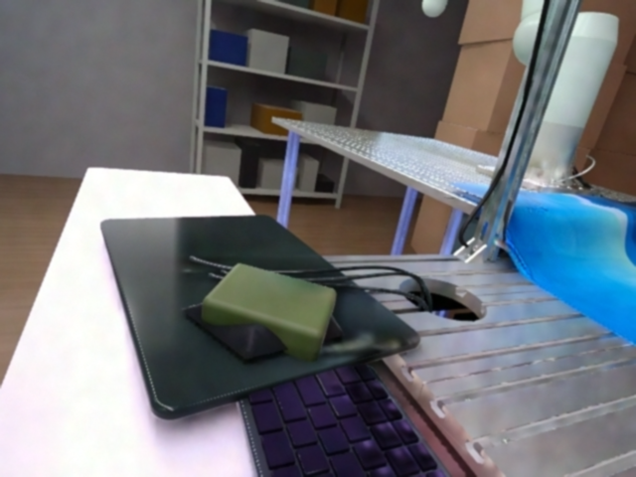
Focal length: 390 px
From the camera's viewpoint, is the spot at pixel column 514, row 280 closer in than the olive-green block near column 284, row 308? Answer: no
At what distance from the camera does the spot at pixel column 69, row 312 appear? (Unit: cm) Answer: 34.8
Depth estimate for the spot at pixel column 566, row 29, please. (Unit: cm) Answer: 50.3
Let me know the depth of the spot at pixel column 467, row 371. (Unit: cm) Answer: 34.2
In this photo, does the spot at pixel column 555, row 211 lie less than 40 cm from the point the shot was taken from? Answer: no
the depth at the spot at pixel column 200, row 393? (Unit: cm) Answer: 25.5
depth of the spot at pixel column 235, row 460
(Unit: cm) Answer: 24.2
